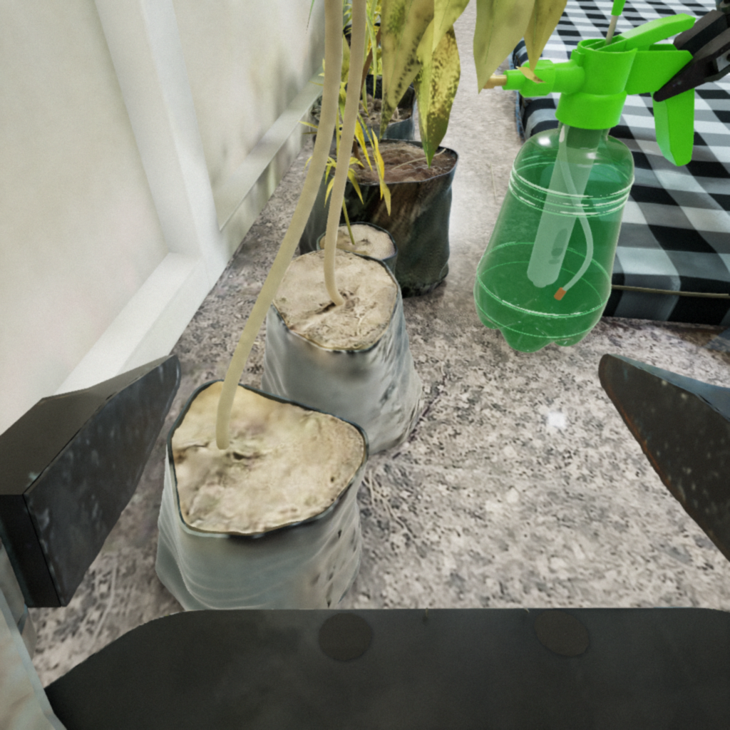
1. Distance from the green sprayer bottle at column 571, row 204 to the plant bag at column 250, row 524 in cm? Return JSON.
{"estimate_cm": 30.0}
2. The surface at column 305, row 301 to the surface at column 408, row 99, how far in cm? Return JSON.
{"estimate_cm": 42.7}
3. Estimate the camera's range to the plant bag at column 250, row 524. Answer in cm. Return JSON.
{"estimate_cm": 22.4}
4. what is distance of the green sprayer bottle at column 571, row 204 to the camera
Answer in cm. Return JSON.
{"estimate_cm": 36.3}
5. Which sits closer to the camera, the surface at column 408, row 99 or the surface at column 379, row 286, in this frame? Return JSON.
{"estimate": "surface at column 379, row 286"}
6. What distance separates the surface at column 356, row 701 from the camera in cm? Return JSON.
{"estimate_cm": 4.1}
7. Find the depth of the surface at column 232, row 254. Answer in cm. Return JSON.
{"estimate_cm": 57.8}
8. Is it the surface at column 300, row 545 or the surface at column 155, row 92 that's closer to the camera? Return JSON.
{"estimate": "surface at column 300, row 545"}
